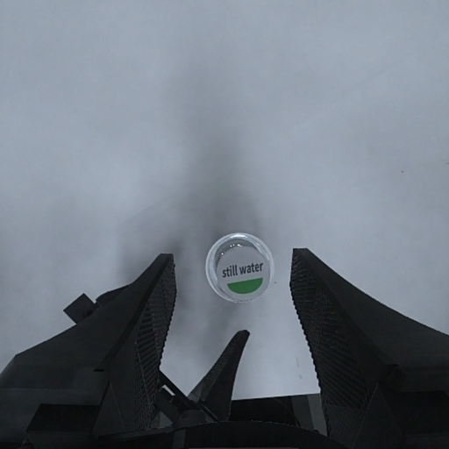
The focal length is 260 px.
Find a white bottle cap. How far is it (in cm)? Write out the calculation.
Position in the image: (245, 263)
Endpoints: (243, 246), (243, 300)
Apparent size = 300 − 246 = 54 px
Real size ≈ 3.0 cm
Distance = focal length × real size ÷ apparent size = 260 × 3.0 ÷ 54 = 14.4 cm
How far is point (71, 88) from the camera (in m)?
0.363
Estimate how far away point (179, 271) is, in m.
0.330
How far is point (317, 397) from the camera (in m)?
0.797
